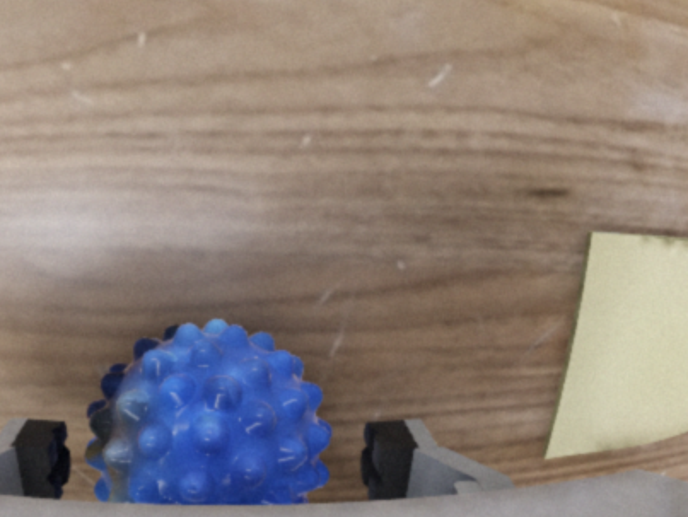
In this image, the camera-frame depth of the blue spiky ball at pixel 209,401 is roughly 12 centimeters.
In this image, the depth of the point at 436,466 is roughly 13 centimeters.
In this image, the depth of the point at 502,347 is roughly 19 centimeters.
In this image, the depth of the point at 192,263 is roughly 16 centimeters.
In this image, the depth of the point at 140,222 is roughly 16 centimeters.
